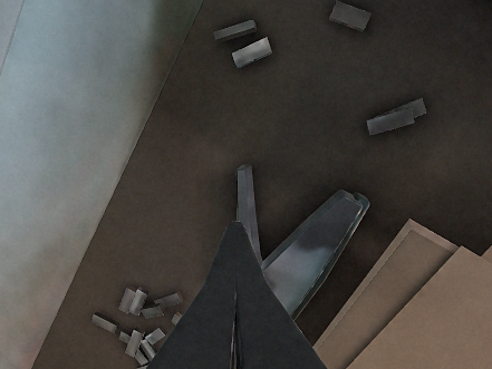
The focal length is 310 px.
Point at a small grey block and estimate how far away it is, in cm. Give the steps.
Position in the image: (353, 16)
Endpoints: (332, 9), (367, 22)
Span in the image = sqrt((367 - 332)^2 + (22 - 9)^2) = 37 px
True span ≈ 2.1 cm
Depth = focal length * true span / span in the image = 310 * 2.1 / 37 = 17.6 cm
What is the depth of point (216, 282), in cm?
7.4
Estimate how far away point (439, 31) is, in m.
0.18
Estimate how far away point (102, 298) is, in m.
0.28
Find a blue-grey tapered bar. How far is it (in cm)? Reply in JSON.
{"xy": [295, 274], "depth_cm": 21.5}
